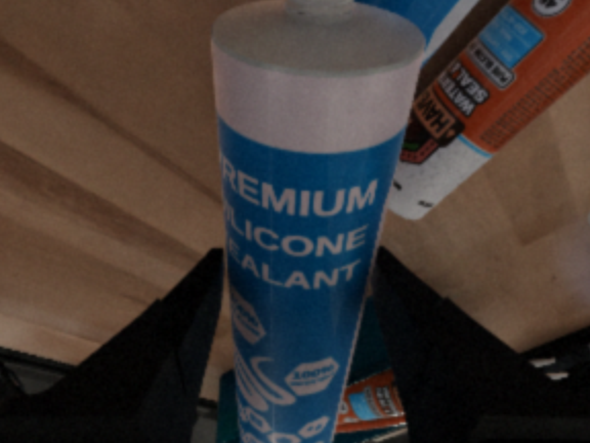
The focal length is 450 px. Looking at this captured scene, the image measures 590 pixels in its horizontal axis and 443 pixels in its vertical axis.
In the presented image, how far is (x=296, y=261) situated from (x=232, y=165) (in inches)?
1.16

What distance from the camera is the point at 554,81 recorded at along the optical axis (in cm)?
19.3

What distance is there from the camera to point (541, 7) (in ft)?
0.604

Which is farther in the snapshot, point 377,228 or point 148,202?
point 148,202

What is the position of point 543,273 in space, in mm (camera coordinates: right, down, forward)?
(243, 49, 449)

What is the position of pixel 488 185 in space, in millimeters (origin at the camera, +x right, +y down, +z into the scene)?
(136, -27, 321)

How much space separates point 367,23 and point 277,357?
0.102 metres

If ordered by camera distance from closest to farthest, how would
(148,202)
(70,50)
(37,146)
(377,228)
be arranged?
(377,228)
(70,50)
(37,146)
(148,202)

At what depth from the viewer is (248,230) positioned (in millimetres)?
116

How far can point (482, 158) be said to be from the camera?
8.79 inches

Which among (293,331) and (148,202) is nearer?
(293,331)

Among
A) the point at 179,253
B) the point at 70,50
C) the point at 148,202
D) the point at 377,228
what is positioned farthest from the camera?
the point at 179,253

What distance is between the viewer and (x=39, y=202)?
0.817ft

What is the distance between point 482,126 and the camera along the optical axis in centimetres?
20.9

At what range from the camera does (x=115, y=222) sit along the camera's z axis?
0.274 meters

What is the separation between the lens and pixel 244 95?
9.1cm

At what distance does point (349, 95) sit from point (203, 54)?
0.138 metres

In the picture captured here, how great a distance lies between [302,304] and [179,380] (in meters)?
0.038

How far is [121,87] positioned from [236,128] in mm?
134

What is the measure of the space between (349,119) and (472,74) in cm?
14.2

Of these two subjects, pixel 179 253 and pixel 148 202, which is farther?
pixel 179 253

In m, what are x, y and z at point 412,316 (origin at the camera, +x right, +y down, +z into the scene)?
(0.029, 0.023, 0.112)

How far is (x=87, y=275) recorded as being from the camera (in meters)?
0.307
